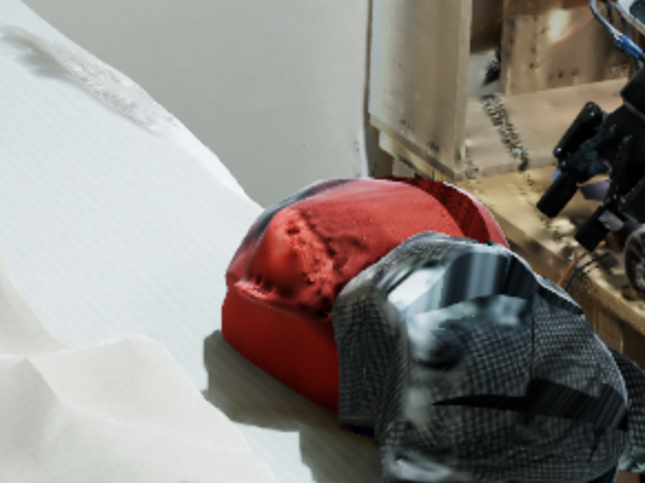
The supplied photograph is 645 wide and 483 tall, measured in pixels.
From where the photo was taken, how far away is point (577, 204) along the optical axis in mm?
4663

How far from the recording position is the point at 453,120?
15.381 ft

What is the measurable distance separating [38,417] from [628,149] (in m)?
0.556

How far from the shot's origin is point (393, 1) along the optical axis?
4791mm

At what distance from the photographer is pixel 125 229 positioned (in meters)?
3.405

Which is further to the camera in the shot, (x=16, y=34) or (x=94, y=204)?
(x=16, y=34)

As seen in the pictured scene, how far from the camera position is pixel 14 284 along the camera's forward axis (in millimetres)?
3134

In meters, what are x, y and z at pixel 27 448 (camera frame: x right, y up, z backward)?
(-0.240, -0.168, -2.766)

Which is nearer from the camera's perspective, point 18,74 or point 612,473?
point 612,473

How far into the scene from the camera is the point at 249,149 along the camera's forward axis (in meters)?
4.876

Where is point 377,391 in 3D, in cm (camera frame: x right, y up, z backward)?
(4.7, -12.7, -286.7)

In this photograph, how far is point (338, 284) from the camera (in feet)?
9.796

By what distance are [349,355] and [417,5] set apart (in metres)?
1.844

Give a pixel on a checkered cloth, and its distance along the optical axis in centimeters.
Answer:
[428,324], 281.1 centimeters

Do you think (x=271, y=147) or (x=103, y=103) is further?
(x=271, y=147)

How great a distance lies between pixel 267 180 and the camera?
491.0 cm

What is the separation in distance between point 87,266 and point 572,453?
0.697 metres

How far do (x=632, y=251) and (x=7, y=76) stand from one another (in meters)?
0.931
